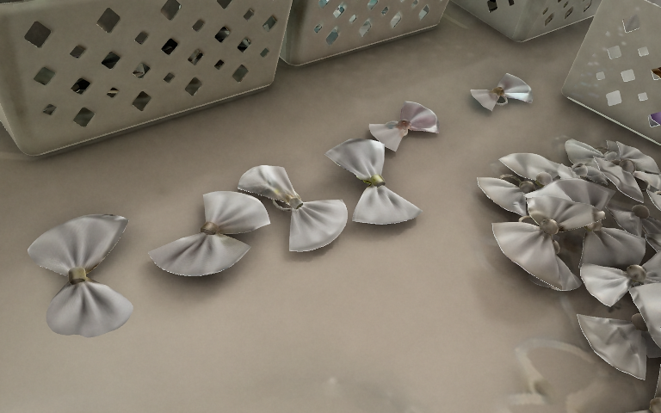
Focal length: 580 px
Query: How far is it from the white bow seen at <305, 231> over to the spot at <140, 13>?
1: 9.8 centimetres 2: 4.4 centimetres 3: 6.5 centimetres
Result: 1: 9.8 centimetres
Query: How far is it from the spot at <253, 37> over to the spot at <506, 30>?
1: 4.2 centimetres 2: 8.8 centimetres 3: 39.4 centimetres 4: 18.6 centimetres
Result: 4: 18.6 centimetres
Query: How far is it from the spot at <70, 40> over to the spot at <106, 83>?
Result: 2.5 centimetres
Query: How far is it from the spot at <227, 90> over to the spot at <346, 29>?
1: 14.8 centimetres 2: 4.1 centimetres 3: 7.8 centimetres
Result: 3: 7.8 centimetres
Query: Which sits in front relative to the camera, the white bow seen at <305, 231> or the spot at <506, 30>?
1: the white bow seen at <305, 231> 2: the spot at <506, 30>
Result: 1: the white bow seen at <305, 231>
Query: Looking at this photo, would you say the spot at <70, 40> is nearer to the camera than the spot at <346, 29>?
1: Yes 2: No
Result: 1: Yes
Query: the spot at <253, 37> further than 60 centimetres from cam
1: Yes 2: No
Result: 2: No
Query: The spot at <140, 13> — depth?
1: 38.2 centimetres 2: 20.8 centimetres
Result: 2: 20.8 centimetres
